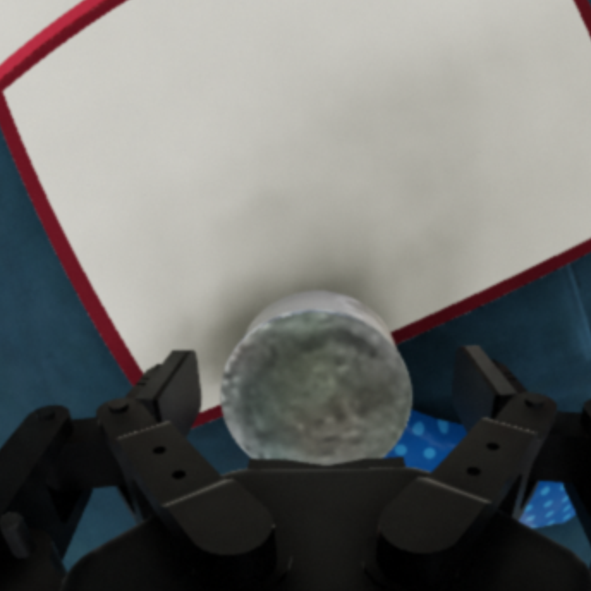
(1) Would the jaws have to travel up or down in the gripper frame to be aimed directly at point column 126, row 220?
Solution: up
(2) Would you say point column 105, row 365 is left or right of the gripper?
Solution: left
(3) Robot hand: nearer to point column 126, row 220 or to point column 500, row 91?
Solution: point column 126, row 220
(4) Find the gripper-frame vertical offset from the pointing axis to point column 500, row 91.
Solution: 95 mm up
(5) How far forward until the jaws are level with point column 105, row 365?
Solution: 12 mm
